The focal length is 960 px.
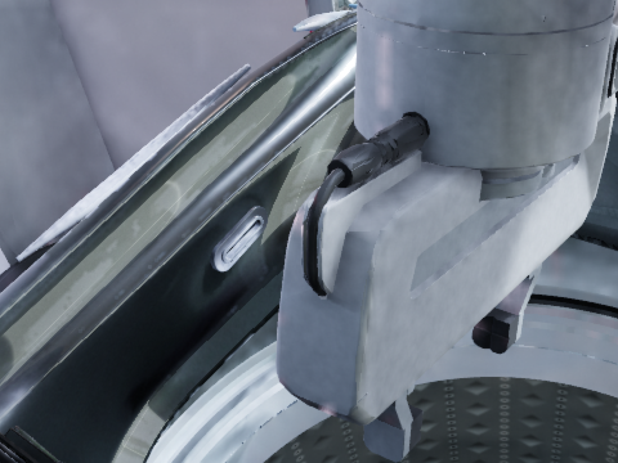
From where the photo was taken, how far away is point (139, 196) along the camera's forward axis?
0.503m

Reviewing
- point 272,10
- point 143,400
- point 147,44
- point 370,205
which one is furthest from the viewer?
point 147,44

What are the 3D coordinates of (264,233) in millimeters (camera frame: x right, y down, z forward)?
(-26, 1, 564)

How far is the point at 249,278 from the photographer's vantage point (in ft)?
1.852

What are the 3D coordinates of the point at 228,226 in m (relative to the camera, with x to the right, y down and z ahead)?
(-0.045, -0.003, 0.541)

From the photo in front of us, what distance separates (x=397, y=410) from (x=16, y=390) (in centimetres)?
20.2

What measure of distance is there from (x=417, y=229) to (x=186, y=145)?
0.245 m

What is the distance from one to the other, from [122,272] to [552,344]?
0.886 feet

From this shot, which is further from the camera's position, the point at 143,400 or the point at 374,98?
the point at 143,400

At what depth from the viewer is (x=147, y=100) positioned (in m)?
1.057

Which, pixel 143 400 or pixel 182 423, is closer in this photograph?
pixel 143 400

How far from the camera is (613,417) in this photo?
0.715 metres

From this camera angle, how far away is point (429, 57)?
0.309 meters

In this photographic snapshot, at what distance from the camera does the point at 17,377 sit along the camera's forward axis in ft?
1.511

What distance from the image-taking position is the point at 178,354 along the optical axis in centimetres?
54.8

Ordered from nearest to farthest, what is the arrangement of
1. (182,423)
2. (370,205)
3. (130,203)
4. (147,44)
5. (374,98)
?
(370,205), (374,98), (130,203), (182,423), (147,44)

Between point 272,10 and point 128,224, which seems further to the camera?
point 272,10

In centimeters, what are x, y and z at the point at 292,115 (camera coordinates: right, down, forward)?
(-1.0, -7.1, 58.3)

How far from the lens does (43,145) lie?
1.119 meters

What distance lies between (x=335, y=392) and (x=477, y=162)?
0.291ft

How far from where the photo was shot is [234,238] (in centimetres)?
54.3

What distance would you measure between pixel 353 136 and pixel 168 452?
0.222 metres

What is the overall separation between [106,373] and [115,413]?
30 millimetres
